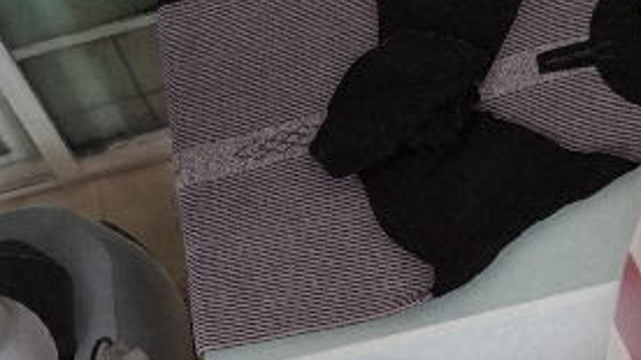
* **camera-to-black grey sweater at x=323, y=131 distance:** 1.3 m
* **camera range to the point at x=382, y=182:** 1.3 m
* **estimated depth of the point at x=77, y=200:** 2.2 m
